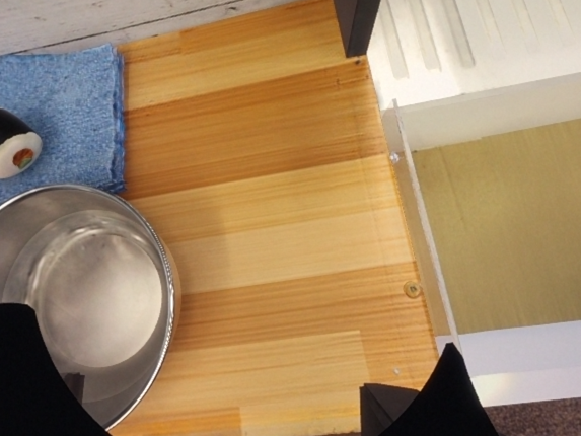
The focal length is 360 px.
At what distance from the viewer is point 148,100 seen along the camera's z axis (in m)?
0.215

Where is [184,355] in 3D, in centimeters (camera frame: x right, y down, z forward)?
(-5.9, 7.3, 19.7)

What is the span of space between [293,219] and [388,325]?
72 mm

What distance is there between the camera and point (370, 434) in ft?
0.222

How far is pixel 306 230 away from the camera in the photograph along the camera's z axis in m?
0.204

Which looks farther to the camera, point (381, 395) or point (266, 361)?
point (266, 361)

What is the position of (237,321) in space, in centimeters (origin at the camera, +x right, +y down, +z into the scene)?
(-3.0, 5.5, 19.8)

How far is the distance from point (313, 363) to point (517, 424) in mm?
662

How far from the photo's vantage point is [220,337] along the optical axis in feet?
0.648

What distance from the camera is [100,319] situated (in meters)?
0.198

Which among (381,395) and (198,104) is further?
(198,104)

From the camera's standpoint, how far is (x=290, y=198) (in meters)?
0.206

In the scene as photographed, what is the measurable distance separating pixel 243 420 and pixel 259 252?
0.278 feet

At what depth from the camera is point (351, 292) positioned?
0.654 ft

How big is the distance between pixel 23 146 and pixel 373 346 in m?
0.215

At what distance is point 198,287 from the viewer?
20.1 cm

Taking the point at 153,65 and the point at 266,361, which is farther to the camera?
the point at 153,65

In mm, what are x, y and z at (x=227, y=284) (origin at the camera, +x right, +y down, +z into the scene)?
(-36, 36, 201)

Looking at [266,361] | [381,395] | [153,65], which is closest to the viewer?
[381,395]

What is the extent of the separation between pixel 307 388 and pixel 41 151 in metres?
0.204

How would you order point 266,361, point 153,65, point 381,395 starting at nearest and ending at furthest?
point 381,395, point 266,361, point 153,65

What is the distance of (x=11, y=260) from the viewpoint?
18.5 cm

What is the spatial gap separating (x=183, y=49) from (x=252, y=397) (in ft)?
0.684
